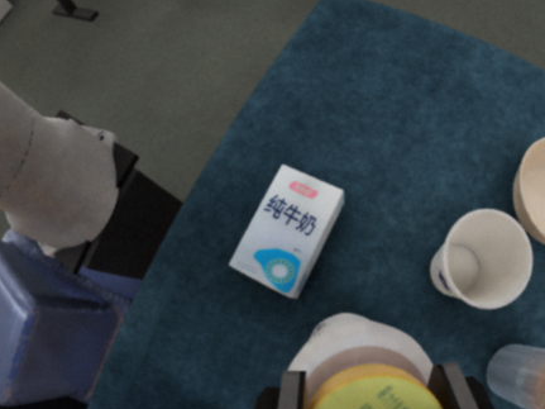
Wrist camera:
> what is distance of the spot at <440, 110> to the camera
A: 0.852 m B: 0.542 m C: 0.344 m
C
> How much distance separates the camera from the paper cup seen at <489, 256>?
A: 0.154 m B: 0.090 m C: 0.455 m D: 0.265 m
D
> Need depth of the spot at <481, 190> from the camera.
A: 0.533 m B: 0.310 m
B
